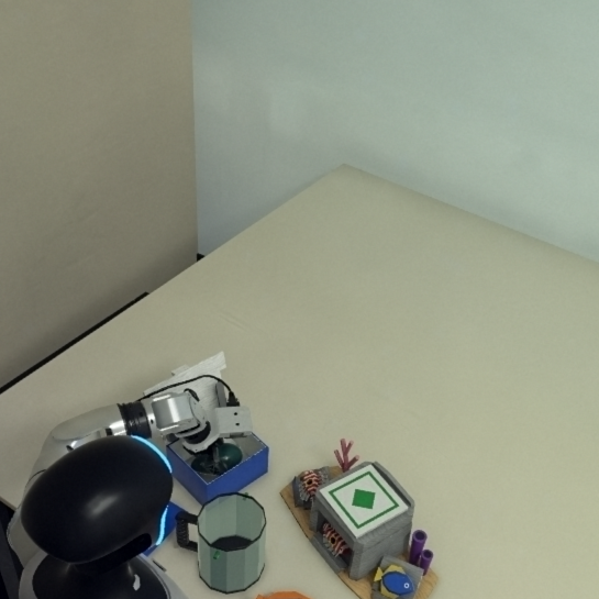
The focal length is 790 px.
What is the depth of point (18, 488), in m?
1.34
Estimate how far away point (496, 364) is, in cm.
173.9
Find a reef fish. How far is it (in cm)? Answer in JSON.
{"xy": [396, 587], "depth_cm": 125.2}
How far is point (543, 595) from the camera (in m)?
1.32
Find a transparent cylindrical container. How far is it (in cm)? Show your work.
Position in the image: (240, 559)
Edges: (215, 495), (232, 593)
Span in the image = sqrt((232 - 215)^2 + (593 - 495)^2) = 99 px
Actual span ≈ 15.6 cm
Depth = focal length * actual span / span in the image = 790 * 15.6 / 99 = 124.5 cm
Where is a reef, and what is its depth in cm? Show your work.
Position in the image: (374, 550)
Edges: (329, 566), (412, 499)
Span in the image = sqrt((412 - 329)^2 + (566 - 499)^2) = 107 px
Actual span ≈ 17.5 cm
Depth = focal length * actual span / span in the image = 790 * 17.5 / 107 = 129.2 cm
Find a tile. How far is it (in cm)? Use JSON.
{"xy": [363, 514], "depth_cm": 126.1}
